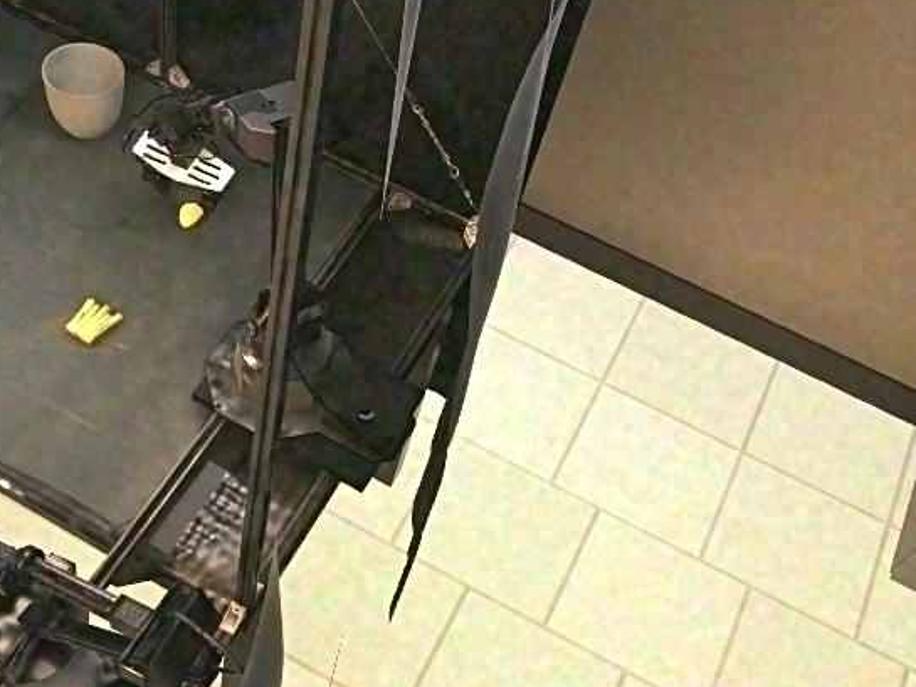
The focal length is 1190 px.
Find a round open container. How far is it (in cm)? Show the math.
Pixel: (83, 93)
Edges: (83, 43), (83, 137)
Apparent size = 137 - 43 = 94 px
Physical size: about 14.6 cm
Depth = focal length * physical size / apparent size = 1190 * 14.6 / 94 = 184.8 cm
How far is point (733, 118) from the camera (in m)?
2.434
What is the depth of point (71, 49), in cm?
186.9
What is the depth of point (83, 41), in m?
2.007
